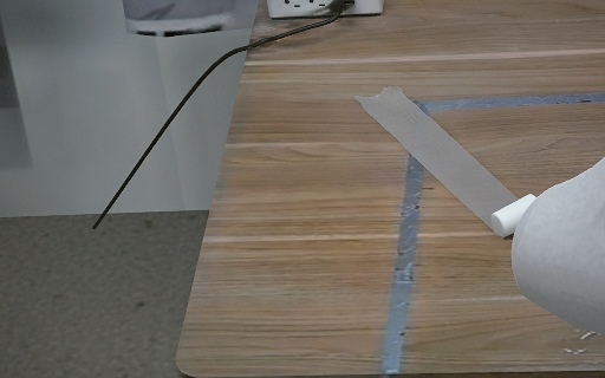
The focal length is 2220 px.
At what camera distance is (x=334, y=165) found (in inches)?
96.22

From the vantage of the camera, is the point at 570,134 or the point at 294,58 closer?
the point at 570,134

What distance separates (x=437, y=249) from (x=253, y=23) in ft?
1.97

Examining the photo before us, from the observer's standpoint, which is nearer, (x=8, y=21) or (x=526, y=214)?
(x=526, y=214)

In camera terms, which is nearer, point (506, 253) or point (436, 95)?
point (506, 253)

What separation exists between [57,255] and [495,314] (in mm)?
1733

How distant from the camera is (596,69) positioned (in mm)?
2544

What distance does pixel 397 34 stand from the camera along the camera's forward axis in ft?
8.69

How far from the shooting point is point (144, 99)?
3.76 metres

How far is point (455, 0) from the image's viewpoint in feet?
8.86

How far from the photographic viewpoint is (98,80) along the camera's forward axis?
374.6 centimetres

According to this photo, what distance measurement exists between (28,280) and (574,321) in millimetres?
2206

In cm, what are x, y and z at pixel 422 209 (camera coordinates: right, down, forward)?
(12.8, 2.2, 236.1)

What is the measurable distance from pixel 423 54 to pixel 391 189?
0.27 metres

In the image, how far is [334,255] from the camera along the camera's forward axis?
2.31 m

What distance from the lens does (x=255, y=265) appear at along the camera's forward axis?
231.4 centimetres

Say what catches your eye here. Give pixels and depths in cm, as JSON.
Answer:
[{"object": "light grey strip", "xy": [449, 160], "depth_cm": 242.9}]

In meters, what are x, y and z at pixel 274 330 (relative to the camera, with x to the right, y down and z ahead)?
(-0.028, 0.142, 2.224)
